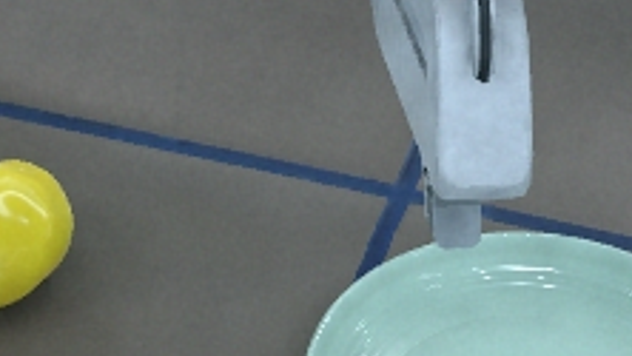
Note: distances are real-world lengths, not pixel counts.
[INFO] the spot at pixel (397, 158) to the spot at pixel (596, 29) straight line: 0.14m
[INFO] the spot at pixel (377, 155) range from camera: 2.57m
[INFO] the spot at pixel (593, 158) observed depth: 2.57m
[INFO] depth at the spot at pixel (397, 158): 2.57m
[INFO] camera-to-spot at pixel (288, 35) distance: 2.63m
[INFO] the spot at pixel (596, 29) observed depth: 2.64m
